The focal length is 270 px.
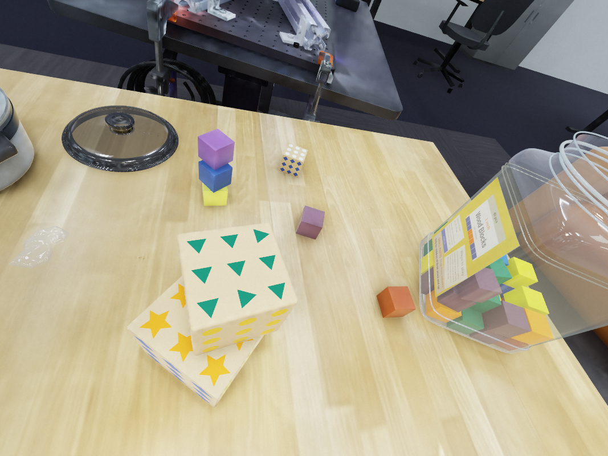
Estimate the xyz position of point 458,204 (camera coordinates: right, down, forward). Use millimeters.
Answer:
(261, -39, 460)

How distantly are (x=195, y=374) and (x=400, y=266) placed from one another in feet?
0.867

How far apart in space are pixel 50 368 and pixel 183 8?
1.796ft

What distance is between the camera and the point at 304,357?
0.245 metres

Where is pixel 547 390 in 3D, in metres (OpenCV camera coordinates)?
(0.265, 0.177, 0.297)

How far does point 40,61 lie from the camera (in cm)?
146.4

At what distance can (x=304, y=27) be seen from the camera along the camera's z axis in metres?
0.482

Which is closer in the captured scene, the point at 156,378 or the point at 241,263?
the point at 241,263

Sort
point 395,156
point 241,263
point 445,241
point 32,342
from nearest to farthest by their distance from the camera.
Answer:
point 241,263, point 32,342, point 445,241, point 395,156

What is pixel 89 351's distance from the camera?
0.668 ft

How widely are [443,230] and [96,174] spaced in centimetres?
40.0

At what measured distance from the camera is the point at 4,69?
1.140 feet

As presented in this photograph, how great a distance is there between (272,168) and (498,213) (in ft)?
0.880

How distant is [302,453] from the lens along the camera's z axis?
20.5cm

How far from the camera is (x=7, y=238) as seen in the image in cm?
23.3

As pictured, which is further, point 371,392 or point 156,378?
point 371,392

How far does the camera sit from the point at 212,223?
301 millimetres
